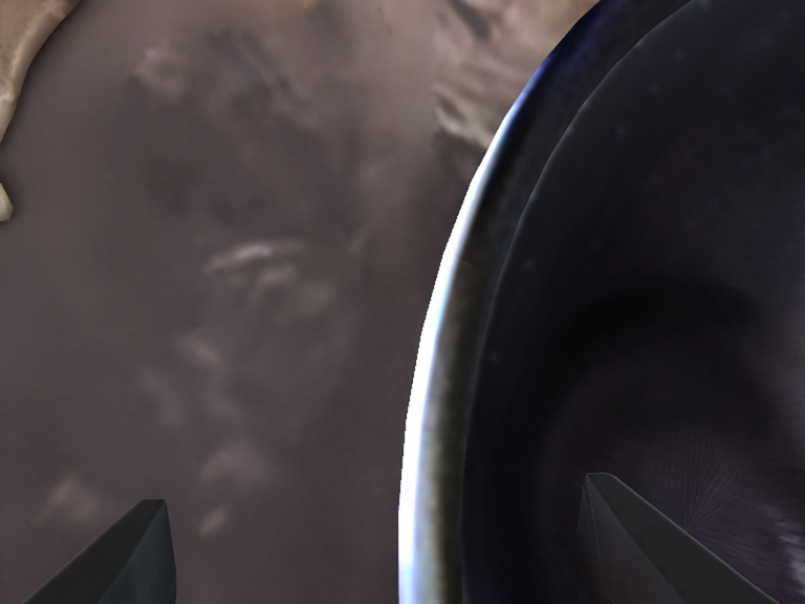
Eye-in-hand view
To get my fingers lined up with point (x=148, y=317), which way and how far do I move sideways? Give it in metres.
left 0.038 m
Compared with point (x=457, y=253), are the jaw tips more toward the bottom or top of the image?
bottom
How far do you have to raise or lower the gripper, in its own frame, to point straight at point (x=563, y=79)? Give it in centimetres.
up 4.6 cm
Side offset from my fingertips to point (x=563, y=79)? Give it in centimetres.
right 2.3 cm
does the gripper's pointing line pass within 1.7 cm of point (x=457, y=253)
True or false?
false
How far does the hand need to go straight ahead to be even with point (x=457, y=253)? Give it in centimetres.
0.6 cm
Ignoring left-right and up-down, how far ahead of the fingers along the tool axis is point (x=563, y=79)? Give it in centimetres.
2.5 cm
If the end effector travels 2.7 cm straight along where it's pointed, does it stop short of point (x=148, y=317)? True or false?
true
